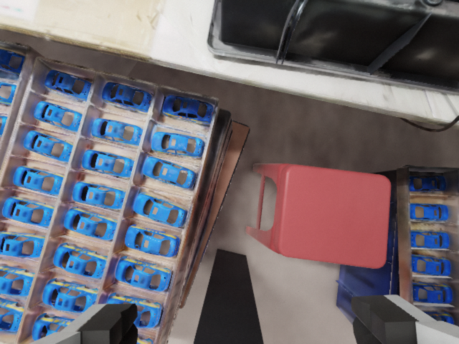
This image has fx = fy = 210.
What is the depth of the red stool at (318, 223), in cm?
54.1
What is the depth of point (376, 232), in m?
0.537
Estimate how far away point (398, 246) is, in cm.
65.0
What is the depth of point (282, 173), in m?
0.586
